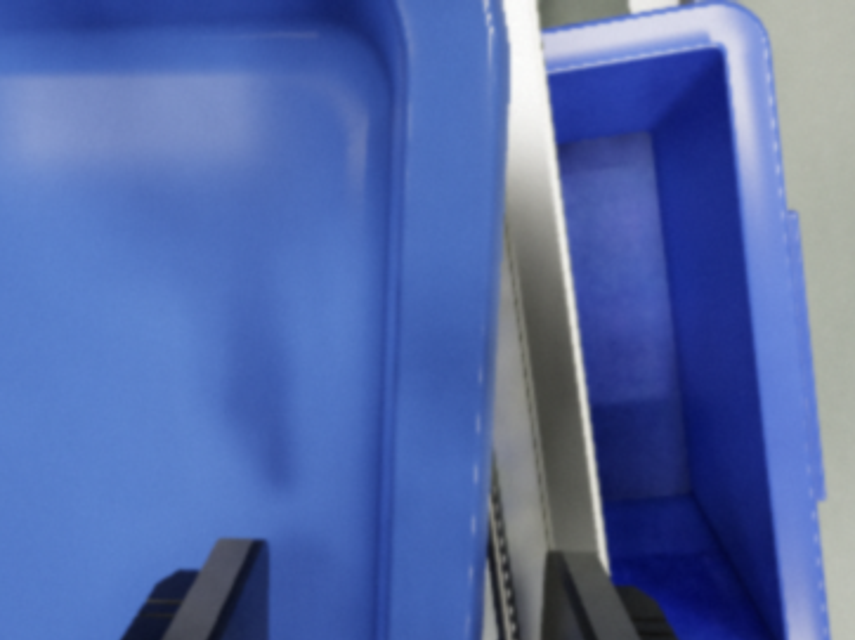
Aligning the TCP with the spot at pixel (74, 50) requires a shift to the left.
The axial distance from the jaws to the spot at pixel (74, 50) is 0.044 meters.
